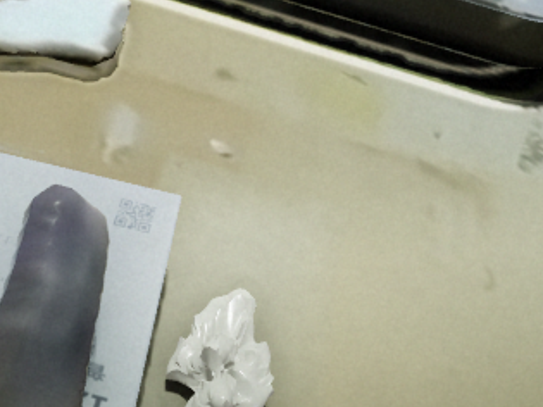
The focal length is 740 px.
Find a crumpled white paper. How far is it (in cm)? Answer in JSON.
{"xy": [221, 381], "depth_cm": 21.4}
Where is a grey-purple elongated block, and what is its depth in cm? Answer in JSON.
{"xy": [59, 250], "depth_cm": 18.1}
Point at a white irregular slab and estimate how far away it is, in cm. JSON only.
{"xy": [87, 35], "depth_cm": 29.8}
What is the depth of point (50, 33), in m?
0.296
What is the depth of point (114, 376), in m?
0.191
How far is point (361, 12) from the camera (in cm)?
33.8
